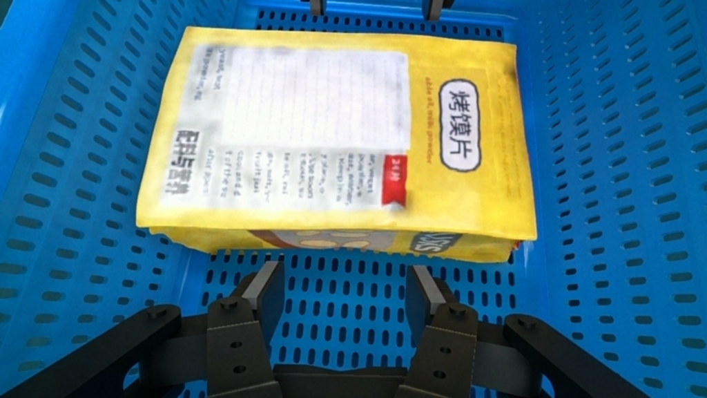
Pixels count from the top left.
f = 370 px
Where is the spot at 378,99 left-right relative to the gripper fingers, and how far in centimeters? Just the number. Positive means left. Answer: -1.4
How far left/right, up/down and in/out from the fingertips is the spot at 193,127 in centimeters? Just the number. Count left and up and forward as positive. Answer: [6.6, 6.6, 1.9]
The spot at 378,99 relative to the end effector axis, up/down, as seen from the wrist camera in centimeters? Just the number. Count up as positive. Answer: 7.8
